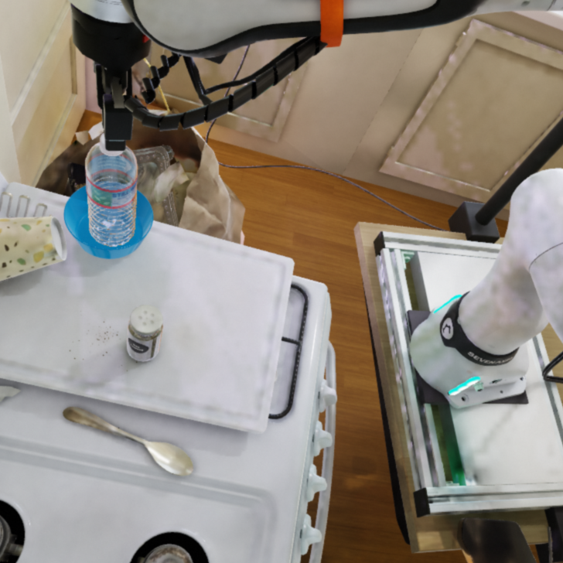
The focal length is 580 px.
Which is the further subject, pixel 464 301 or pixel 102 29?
pixel 464 301

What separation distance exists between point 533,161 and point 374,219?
1.261m

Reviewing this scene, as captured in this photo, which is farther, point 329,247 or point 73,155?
point 329,247

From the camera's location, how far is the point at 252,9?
399 mm

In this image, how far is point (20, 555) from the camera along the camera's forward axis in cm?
71.0

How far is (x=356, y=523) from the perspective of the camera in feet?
5.625

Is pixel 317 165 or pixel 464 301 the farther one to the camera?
pixel 317 165

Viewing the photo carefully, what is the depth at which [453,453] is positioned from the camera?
0.947 meters

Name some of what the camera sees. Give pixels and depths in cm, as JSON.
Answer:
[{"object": "water bottle", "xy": [113, 204], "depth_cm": 77.2}, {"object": "cream spotted paper cup", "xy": [13, 242], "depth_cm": 74.5}]

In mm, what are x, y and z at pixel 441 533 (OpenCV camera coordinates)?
(251, 394, 903)

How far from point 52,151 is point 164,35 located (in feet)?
5.247

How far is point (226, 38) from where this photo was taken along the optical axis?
1.376 ft

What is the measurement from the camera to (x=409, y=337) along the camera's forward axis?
1.025 meters

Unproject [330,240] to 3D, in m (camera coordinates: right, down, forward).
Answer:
(0.188, -0.154, 2.206)

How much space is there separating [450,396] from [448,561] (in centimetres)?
102.3

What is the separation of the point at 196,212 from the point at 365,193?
54.12 inches

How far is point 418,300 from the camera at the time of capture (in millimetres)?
1099

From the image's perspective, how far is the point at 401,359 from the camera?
99.5 centimetres
